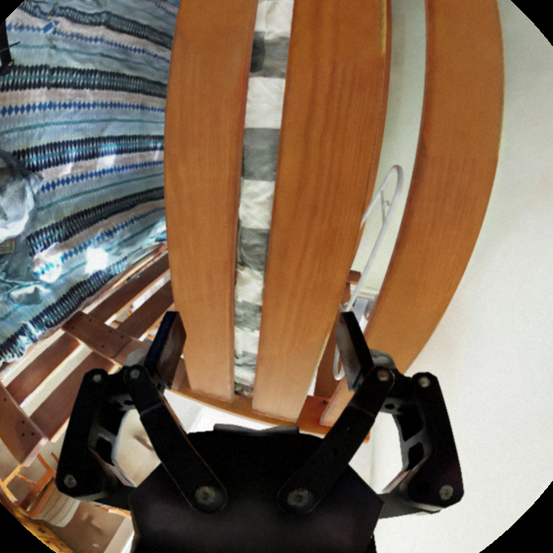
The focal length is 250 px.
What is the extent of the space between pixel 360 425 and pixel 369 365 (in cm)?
3.3

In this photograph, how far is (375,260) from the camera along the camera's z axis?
156.1 centimetres

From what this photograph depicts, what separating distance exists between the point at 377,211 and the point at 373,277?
46.4 cm

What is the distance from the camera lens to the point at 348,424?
6.9 cm

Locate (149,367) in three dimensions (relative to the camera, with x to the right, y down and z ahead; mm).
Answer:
(-54, 40, 93)

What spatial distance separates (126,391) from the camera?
0.271 ft

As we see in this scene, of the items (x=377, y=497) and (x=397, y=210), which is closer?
(x=377, y=497)

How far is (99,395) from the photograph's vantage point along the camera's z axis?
74 millimetres

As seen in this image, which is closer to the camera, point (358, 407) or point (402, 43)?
point (358, 407)

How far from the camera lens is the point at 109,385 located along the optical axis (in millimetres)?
81

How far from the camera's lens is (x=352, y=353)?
0.105 metres

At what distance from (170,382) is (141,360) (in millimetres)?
19

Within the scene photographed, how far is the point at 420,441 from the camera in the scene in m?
0.069

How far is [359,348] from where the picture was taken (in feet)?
0.342

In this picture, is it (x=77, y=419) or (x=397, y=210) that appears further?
(x=397, y=210)

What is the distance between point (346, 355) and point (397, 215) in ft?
4.980

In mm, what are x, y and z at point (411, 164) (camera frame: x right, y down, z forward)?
(809, -652, 1215)
